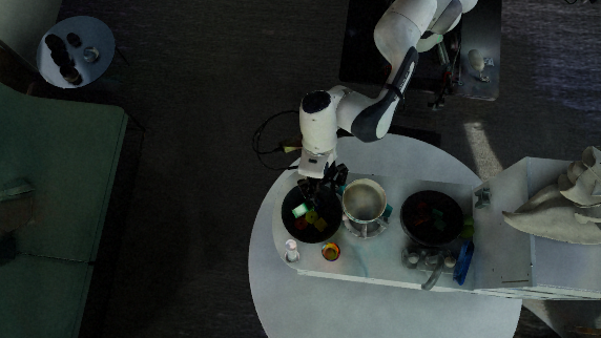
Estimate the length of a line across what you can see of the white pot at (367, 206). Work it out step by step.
Actual size ~ 12.7 cm
Edge pixels: (356, 179), (372, 221)
Size in the image = sqrt((372 - 356)**2 + (221 - 179)**2) = 45 px
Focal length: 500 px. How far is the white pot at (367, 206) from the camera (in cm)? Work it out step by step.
Depth = focal length * actual size / size in the image = 500 * 12.7 / 45 = 141.1 cm
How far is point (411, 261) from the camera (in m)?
1.395
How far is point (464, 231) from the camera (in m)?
1.413
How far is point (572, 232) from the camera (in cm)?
105.7
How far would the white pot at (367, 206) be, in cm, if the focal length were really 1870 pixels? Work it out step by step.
Depth = focal length * actual size / size in the image = 1870 * 12.7 / 45 = 527.8 cm
